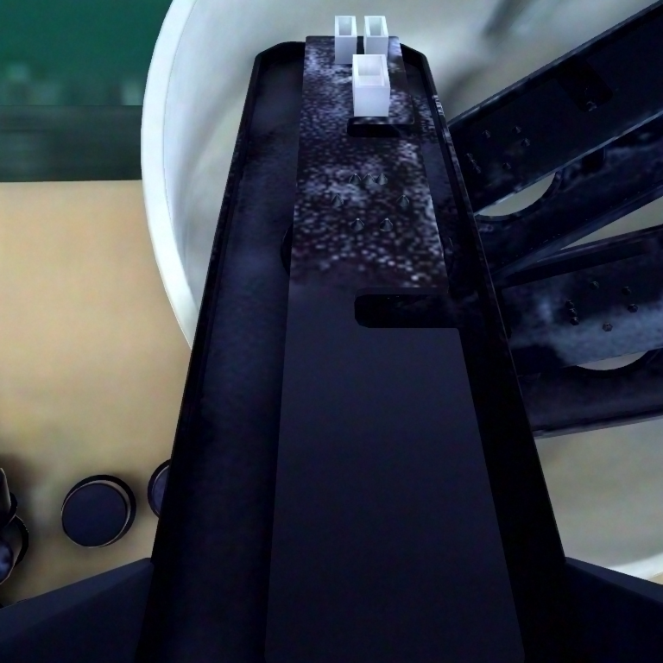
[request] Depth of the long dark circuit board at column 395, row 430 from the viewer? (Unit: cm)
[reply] 7.3cm, roughly.
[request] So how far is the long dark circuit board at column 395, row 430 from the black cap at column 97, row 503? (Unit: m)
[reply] 0.121m
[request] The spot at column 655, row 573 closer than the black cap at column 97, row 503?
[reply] Yes.
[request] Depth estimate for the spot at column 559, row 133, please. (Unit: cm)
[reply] Estimated at 14.9cm.
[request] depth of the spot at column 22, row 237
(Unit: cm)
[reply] Its depth is about 18.1cm.
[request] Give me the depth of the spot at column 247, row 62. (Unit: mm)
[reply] Maybe 169mm.
